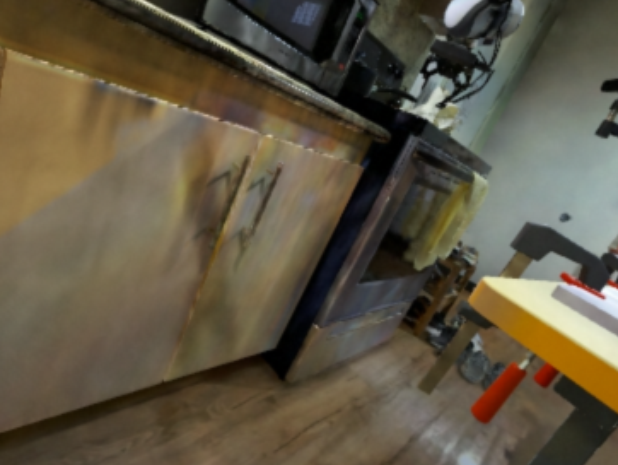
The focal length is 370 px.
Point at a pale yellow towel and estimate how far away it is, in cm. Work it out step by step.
Position in the image: (449, 216)
Opposite edges: (419, 269), (481, 176)
Apparent span = √((481 − 419)² + (269 − 176)²) = 112 px
Actual span ≈ 38.8 cm
Distance from the camera = focal length × actual span ÷ apparent span = 370 × 38.8 ÷ 112 = 128.2 cm
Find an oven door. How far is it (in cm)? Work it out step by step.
Position in the image: (402, 226)
Opposite edges: (356, 316), (448, 155)
Apparent span = √((448 − 356)² + (316 − 155)²) = 185 px
Actual span ≈ 60.5 cm
Distance from the camera = focal length × actual span ÷ apparent span = 370 × 60.5 ÷ 185 = 121.0 cm
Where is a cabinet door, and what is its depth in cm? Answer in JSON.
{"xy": [130, 170], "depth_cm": 57.6}
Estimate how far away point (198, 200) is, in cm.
69.5
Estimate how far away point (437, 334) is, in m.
1.927
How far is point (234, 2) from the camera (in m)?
0.714
